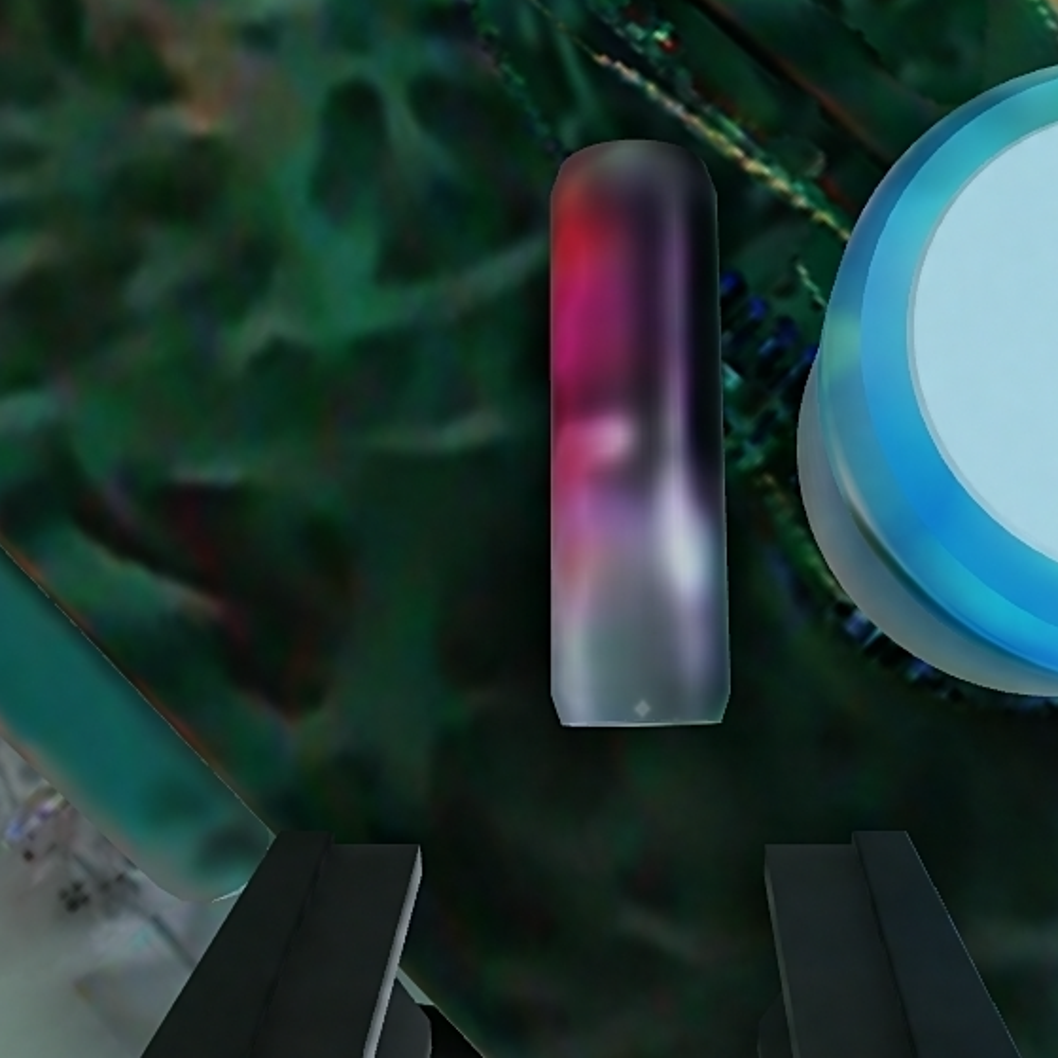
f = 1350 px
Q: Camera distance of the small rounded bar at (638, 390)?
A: That's 13.3 cm.
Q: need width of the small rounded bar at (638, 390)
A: Approximately 1.8 cm.
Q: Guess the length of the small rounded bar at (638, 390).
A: Approximately 5.9 cm.
